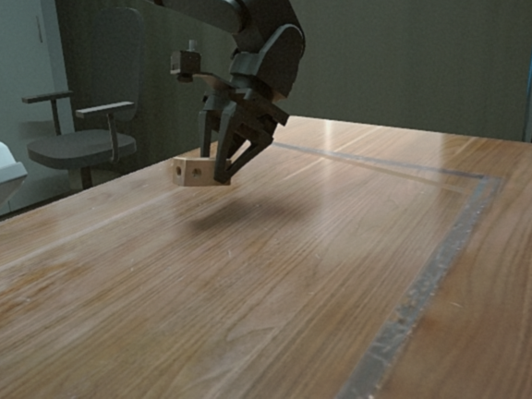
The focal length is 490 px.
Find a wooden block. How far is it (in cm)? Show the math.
Location: (195, 175)
Edges: (201, 158), (201, 186)
Size in pixels = 186 - 158 = 28 px
Real size: about 3.2 cm
Distance = focal length * real size / size in pixels = 490 * 3.2 / 28 = 56.0 cm
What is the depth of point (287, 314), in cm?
39.9
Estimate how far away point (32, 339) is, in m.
0.38
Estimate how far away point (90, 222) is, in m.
0.59
